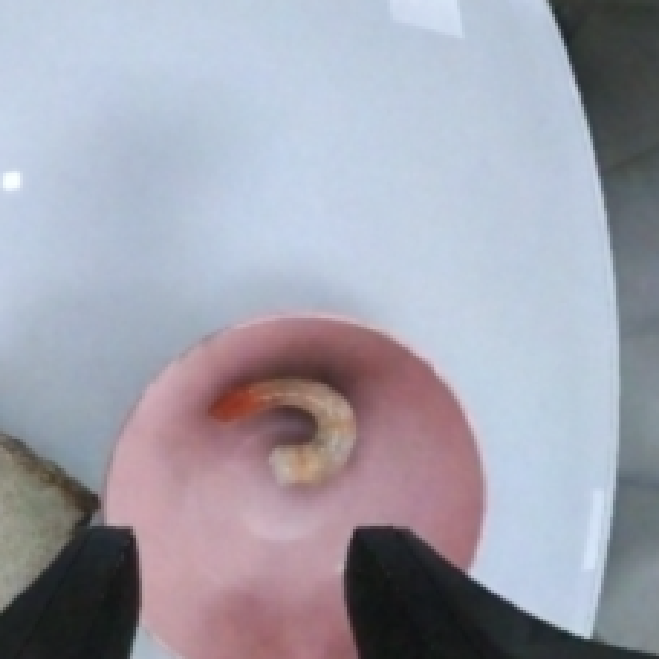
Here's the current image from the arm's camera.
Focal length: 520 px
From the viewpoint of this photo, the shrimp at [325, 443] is 19.4 centimeters away.
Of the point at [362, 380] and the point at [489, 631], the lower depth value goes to the point at [489, 631].
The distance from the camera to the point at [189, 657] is 14.0 centimeters.
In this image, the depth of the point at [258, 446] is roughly 20.1 centimeters.
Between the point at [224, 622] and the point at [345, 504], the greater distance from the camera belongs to the point at [345, 504].
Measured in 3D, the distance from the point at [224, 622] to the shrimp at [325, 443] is 8.0 centimeters.
